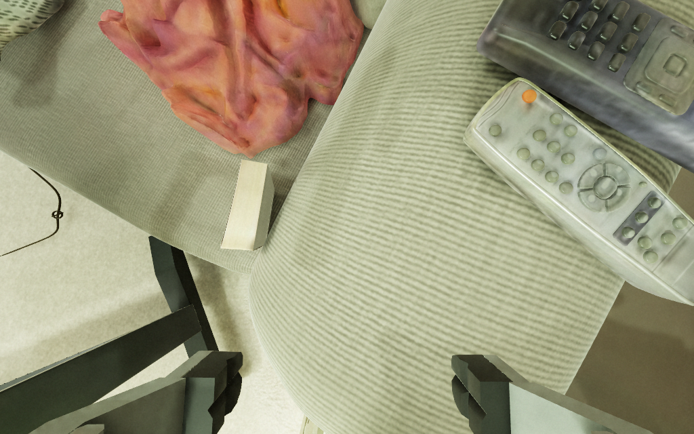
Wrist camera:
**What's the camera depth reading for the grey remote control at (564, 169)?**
4.9 inches

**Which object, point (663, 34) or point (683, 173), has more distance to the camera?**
Point (683, 173)

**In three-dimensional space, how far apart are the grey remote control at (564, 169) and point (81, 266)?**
52.7 inches

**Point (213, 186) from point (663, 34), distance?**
21.1 inches

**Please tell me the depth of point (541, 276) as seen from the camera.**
5.6 inches

